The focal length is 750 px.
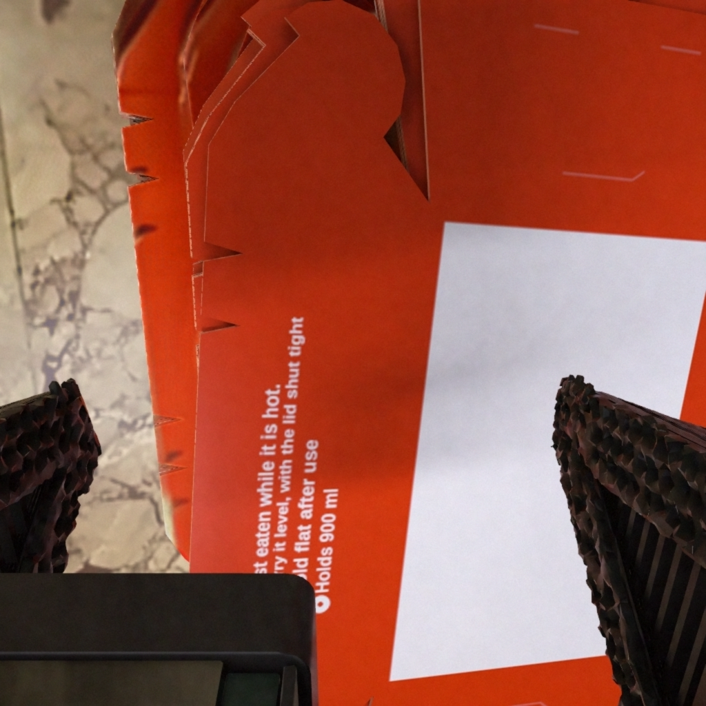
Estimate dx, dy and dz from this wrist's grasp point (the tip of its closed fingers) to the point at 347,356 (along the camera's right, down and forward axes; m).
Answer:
(0.003, -0.011, 0.087)

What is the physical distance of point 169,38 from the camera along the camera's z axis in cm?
26.6

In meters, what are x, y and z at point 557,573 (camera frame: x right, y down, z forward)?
(0.075, 0.081, 0.277)

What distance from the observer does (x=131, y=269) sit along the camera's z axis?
761 mm

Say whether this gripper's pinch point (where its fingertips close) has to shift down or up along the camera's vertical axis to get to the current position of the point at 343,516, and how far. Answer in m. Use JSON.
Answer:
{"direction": "down", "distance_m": 0.041}

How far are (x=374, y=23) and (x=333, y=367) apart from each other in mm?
99

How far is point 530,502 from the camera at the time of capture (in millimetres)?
266

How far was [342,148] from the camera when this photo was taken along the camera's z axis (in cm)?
21.5

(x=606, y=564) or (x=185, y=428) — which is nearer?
(x=606, y=564)

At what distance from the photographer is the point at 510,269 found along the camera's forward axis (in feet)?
0.788

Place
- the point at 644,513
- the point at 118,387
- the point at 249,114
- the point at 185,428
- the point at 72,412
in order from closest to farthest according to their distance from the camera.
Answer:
the point at 644,513
the point at 72,412
the point at 249,114
the point at 185,428
the point at 118,387

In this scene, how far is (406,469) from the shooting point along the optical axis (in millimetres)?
248

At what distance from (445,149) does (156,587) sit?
18.6 cm

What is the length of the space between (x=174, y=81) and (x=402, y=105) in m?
0.096

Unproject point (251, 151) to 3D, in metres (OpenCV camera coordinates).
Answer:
(-0.028, -0.056, 0.208)

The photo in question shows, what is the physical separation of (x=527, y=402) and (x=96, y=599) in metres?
0.210

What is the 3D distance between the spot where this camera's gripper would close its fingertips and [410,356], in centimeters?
9.7

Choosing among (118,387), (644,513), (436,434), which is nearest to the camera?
(644,513)

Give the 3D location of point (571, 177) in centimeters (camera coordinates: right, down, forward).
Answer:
(6.9, -5.5, 23.8)

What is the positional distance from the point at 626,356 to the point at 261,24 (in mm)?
161

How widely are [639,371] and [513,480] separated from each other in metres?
0.059

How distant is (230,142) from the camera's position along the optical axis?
0.206 m

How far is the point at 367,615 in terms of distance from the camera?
25.8cm

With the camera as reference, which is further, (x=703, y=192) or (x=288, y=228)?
(x=703, y=192)

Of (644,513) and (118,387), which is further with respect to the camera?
(118,387)

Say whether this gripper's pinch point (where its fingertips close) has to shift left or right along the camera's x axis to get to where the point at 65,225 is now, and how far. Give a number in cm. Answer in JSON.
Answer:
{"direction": "left", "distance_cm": 27.5}

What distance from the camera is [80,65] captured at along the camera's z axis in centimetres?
70.2
